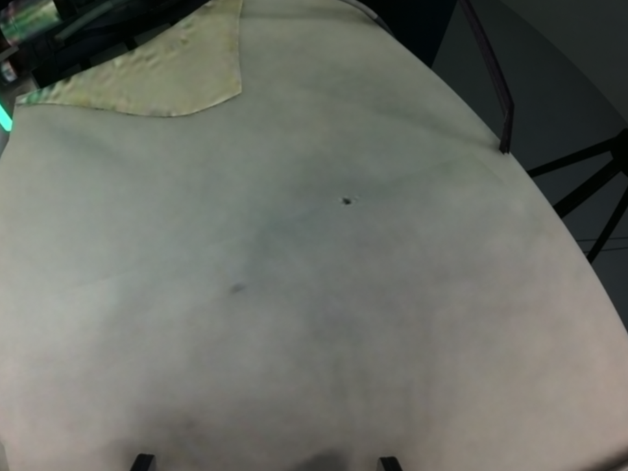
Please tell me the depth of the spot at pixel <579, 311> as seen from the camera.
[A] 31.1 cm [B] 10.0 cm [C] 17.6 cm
[C]
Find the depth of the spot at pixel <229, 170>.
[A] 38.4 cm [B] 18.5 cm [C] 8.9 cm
[B]
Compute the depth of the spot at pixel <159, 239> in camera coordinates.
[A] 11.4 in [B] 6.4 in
[B]
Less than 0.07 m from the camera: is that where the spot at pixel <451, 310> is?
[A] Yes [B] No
[B]
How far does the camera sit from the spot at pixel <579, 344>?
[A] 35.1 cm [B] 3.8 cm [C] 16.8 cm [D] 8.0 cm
[C]
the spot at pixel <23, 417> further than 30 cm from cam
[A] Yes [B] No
[B]
